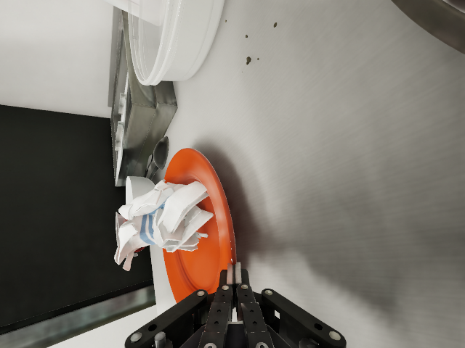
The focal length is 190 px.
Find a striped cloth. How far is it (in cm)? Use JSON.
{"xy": [168, 221], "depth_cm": 24.4}
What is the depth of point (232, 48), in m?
0.238
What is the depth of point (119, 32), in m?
0.491
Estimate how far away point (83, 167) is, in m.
0.691
